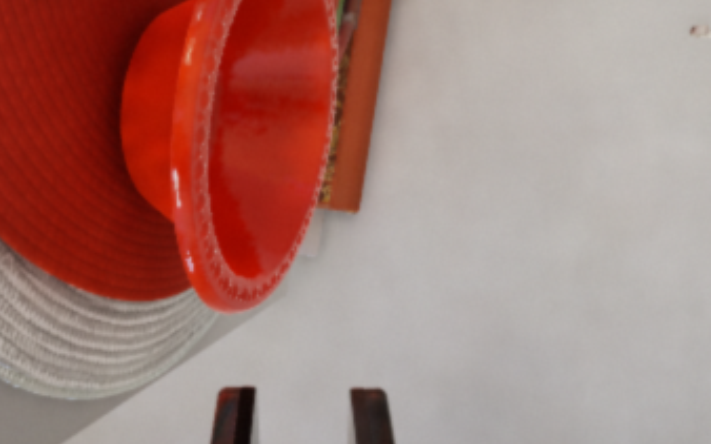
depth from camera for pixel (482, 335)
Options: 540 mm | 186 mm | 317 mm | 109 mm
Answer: 540 mm
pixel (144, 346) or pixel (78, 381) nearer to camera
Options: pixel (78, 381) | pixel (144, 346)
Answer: pixel (78, 381)
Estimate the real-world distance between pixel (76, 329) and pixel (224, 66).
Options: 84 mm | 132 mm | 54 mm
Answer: 132 mm
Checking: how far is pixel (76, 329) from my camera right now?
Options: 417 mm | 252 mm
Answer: 252 mm
